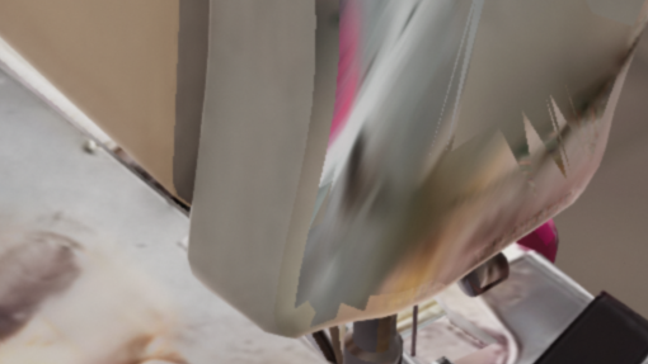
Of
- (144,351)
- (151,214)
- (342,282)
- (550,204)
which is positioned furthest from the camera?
(151,214)

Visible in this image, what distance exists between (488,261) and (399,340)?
2.7 cm

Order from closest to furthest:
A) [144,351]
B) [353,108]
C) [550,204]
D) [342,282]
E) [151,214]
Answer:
1. [353,108]
2. [342,282]
3. [550,204]
4. [144,351]
5. [151,214]

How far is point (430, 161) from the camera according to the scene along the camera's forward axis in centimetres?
37.8

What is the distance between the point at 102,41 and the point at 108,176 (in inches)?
6.70

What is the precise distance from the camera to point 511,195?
393 mm

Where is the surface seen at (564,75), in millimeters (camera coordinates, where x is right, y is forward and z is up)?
(40, 386, 18)

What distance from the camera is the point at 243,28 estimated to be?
34.2 centimetres

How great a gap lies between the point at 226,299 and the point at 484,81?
0.055 metres

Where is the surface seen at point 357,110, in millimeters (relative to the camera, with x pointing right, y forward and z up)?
(5, 350, 11)

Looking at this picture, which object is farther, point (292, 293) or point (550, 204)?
point (550, 204)

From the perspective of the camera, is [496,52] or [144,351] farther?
[144,351]

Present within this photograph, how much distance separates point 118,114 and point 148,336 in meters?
0.128

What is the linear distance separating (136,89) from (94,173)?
0.175 m

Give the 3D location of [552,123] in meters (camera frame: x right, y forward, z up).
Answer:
(0.039, 0.391, 0.010)

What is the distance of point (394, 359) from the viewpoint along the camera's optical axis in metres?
0.429

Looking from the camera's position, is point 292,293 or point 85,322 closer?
point 292,293

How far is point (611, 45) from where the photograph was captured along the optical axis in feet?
1.270

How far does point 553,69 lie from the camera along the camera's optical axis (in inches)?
15.10

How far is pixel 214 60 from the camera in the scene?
1.150 ft

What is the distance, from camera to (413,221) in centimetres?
38.0

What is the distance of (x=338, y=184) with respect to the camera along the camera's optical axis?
1.169 ft

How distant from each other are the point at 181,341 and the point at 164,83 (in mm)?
143
